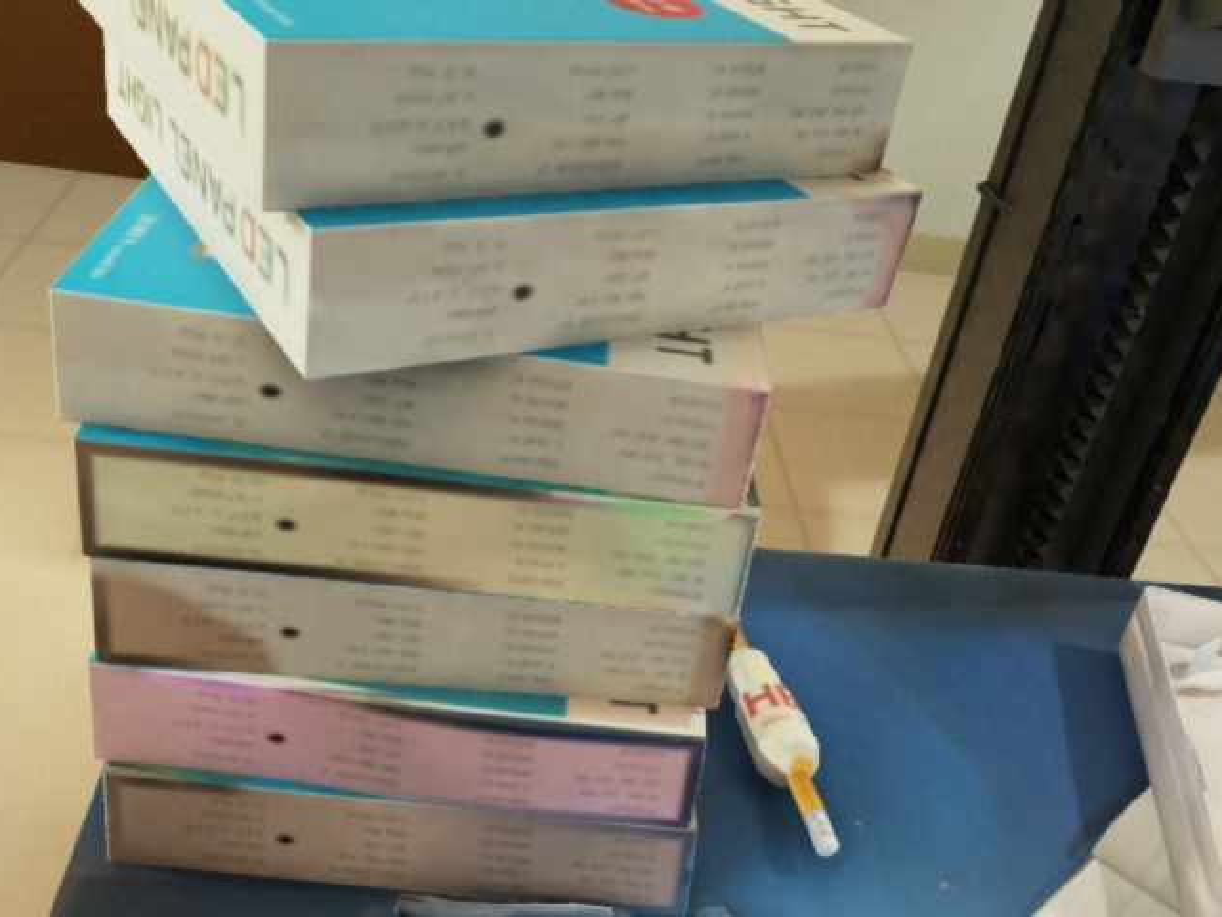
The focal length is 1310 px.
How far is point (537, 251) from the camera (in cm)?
30.7
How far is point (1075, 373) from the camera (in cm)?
76.0
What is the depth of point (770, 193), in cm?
34.1
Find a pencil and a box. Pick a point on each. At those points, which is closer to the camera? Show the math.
Pencil: at (793, 757), depth ≈ 45.7 cm
Box: at (617, 759), depth ≈ 38.0 cm
Depths: 38.0 < 45.7
Closer: box
